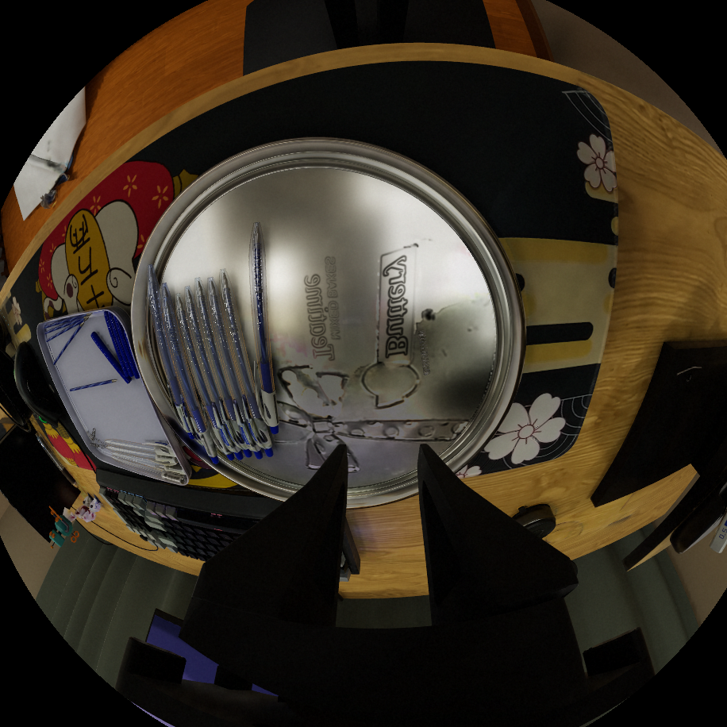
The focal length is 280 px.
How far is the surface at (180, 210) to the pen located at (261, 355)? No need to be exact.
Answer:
4 inches
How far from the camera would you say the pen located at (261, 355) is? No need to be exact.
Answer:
6 inches
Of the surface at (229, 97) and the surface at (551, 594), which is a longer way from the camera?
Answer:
The surface at (229, 97)
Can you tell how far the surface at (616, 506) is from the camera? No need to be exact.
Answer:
11 inches
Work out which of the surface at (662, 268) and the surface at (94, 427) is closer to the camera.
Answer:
The surface at (662, 268)
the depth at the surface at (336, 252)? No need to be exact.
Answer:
5 inches
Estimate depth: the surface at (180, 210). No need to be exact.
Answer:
5 inches
